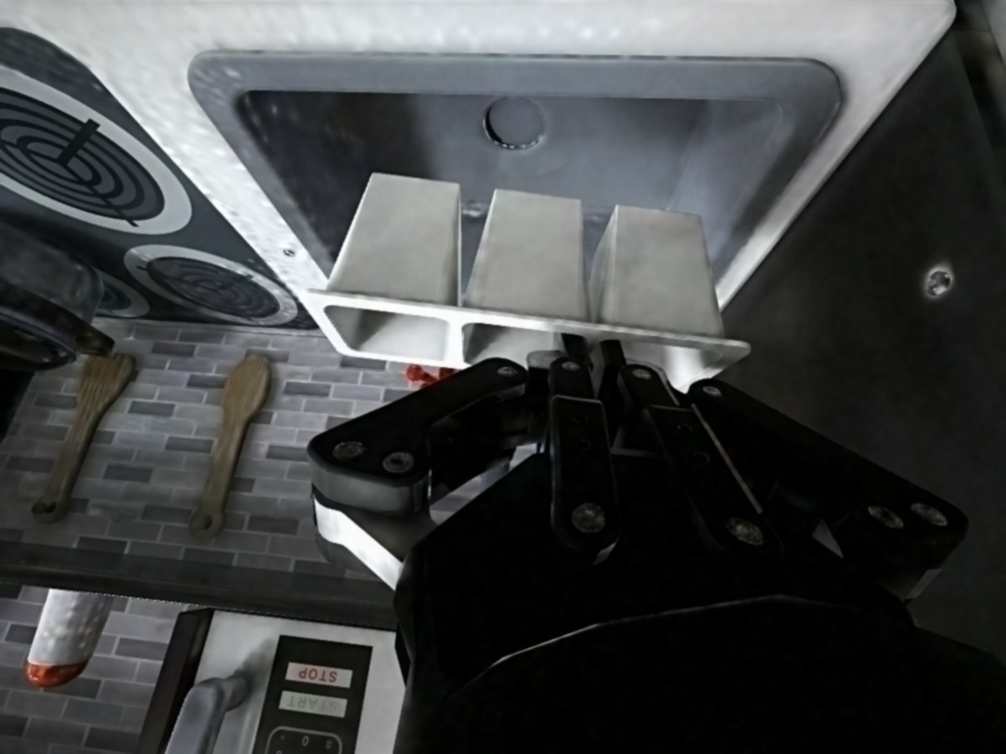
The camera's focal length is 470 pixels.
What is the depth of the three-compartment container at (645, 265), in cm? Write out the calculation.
Real span ~ 12.1 cm
Opposite edges: (336, 261), (719, 306)
Span in the image = sqrt((719 - 336)**2 + (306 - 261)**2) = 386 px
Depth = focal length * real span / span in the image = 470 * 12.1 / 386 = 14.7 cm
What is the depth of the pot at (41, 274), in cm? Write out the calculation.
Real span ~ 5.7 cm
Opposite edges: (34, 325), (75, 254)
Span in the image = sqrt((75 - 34)**2 + (325 - 254)**2) = 82 px
Depth = focal length * real span / span in the image = 470 * 5.7 / 82 = 32.7 cm
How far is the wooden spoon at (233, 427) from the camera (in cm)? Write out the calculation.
Real span ~ 15.6 cm
Opposite edges: (197, 537), (258, 354)
Span in the image = sqrt((258 - 197)**2 + (537 - 354)**2) = 193 px
Depth = focal length * real span / span in the image = 470 * 15.6 / 193 = 38.0 cm
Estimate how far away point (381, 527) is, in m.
0.083
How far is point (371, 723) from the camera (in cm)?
22.0
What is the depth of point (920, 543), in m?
0.084
